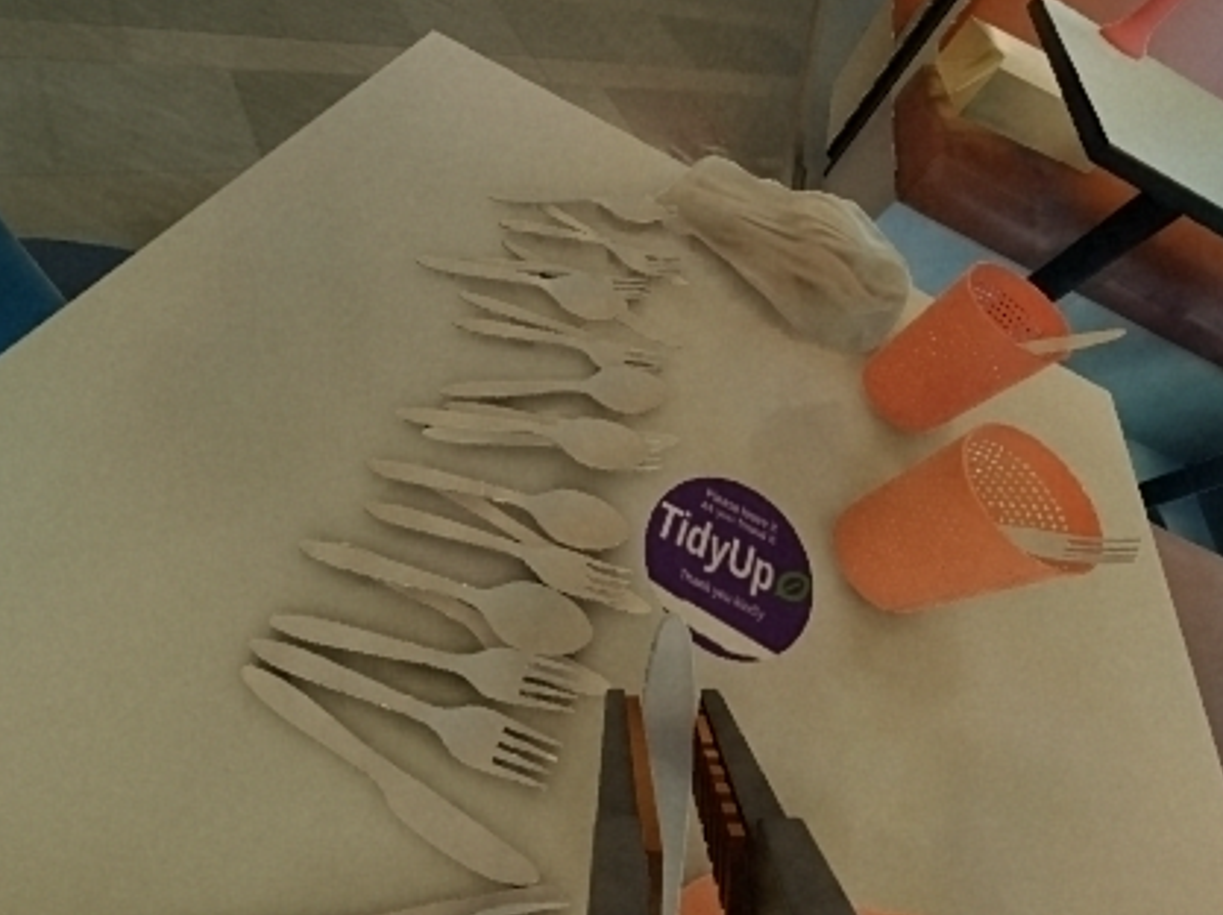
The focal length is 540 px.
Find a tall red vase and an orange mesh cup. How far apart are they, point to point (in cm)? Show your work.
Tall red vase: at (1130, 36), depth: about 96.0 cm
Orange mesh cup: at (937, 329), depth: about 39.7 cm
Offset across the image: about 95.2 cm
Depth offset = 96.0 - 39.7 = 56.3 cm
Straight-line distance = sqrt(offset across the image^2 + depth offset^2) = sqrt(95.2^2 + 56.3^2) = 110.6 cm
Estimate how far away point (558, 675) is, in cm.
27.7
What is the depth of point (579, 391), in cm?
35.3
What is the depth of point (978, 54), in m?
1.293
